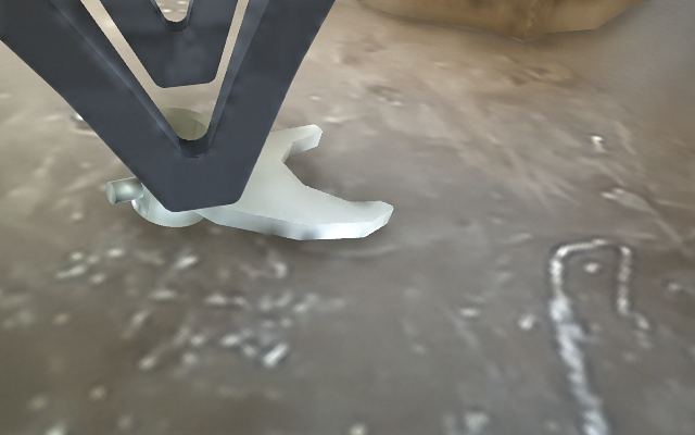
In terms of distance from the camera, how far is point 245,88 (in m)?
0.110

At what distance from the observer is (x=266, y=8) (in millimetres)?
97

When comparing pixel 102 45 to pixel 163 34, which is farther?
pixel 163 34

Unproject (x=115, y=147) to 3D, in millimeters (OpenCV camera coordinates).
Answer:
(-40, -12, 113)

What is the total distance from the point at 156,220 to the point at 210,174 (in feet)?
0.129

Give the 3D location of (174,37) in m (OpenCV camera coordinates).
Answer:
(-0.042, -0.043, 0.159)

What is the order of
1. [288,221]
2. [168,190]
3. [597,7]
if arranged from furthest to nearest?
[597,7] → [288,221] → [168,190]

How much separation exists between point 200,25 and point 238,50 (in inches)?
2.21

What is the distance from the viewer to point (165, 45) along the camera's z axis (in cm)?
16.0

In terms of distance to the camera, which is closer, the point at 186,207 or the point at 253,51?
the point at 253,51

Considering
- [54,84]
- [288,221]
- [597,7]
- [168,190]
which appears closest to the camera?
[54,84]

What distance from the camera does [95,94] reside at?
103 mm

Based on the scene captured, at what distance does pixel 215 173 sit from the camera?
0.123 m

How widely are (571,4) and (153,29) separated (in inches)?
7.28

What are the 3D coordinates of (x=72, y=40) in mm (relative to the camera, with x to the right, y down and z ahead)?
(-39, -25, 93)

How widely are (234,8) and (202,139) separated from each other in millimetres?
51

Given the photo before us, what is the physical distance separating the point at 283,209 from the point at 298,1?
64mm

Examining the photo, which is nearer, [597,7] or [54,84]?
[54,84]

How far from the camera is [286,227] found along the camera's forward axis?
15.0cm

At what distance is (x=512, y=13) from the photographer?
0.264 meters

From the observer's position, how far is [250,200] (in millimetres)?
151

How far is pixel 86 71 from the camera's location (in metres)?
0.099
